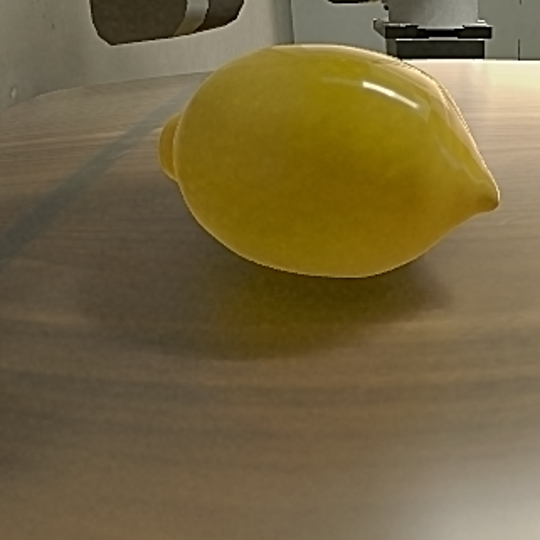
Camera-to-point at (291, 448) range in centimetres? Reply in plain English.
7.7 centimetres from the camera.
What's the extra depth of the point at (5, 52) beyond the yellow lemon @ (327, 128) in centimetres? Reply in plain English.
31.5 centimetres farther.
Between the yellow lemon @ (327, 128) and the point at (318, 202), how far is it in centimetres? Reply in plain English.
Approximately 1.4 centimetres.
